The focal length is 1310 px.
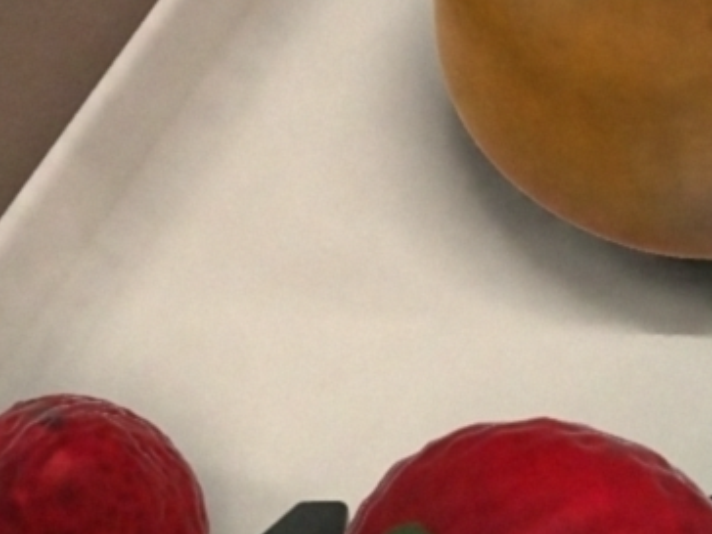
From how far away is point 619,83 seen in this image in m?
0.149

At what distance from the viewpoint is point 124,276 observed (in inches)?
7.53

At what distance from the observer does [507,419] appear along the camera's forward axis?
17.6 centimetres

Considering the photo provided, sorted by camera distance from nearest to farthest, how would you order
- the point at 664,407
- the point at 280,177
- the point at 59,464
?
the point at 59,464 < the point at 664,407 < the point at 280,177

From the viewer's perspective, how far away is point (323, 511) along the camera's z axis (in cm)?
10.3

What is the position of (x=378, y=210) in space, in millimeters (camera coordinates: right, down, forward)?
(3, -8, 193)

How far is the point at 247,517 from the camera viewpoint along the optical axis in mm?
172

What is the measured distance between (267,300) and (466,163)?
0.037 meters

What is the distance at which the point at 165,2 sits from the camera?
198 mm

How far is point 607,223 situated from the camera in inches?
6.60

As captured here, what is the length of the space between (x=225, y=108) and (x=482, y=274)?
0.050 metres

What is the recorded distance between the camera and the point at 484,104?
0.559 feet

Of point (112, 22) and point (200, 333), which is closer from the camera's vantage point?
point (200, 333)

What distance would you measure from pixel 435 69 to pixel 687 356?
61mm

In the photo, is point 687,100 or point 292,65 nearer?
point 687,100

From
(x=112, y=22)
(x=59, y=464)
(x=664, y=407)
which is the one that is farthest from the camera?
(x=112, y=22)

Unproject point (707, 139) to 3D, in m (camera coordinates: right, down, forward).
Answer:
(0.040, -0.015, 0.150)

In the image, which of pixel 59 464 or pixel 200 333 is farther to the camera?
pixel 200 333

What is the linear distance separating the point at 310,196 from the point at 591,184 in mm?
49

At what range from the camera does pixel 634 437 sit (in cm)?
17.3

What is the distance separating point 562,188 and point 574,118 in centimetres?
1.4

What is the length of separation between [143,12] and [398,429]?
3.54 inches

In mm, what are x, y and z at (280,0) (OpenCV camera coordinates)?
(-12, -44, 213)
